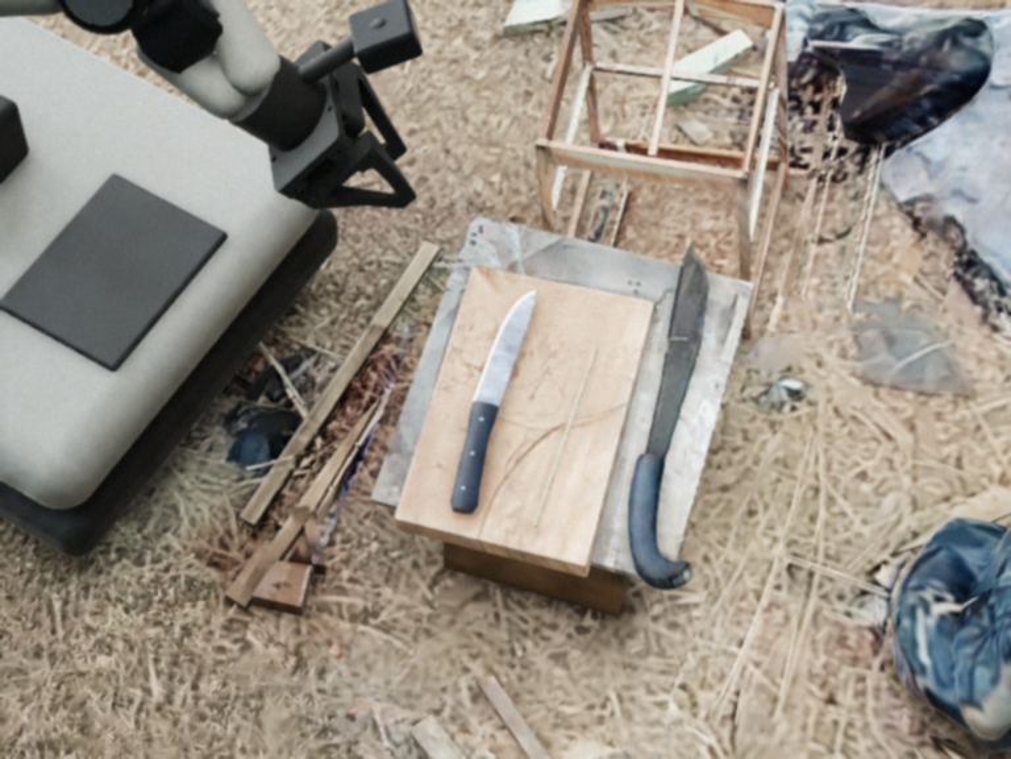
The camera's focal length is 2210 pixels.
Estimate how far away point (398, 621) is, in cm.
230.4
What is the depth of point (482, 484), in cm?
216.4
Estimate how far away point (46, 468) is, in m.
2.17
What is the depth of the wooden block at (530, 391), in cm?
232.1
